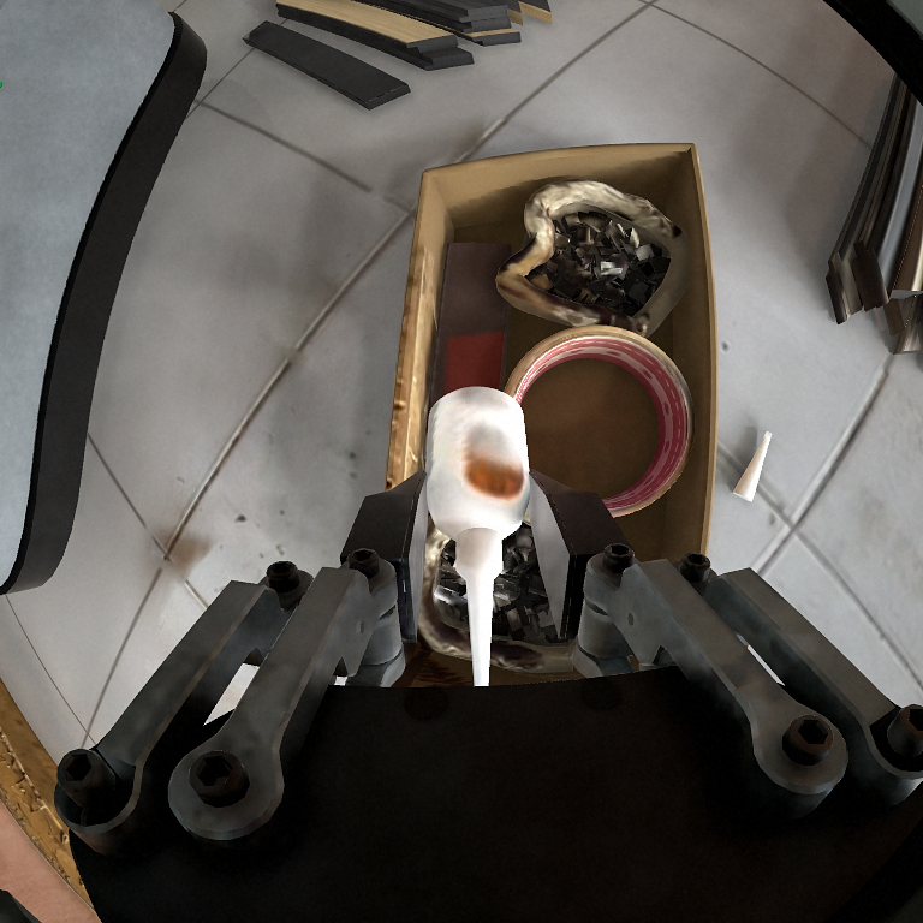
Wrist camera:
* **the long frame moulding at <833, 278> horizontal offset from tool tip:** 0.225 m right
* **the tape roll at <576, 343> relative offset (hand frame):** 0.048 m right / 0.033 m up / 0.080 m forward
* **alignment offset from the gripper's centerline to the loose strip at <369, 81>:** 0.072 m left / 0.228 m up
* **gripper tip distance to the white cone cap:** 0.175 m
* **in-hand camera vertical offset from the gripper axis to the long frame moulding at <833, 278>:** 0.087 m up
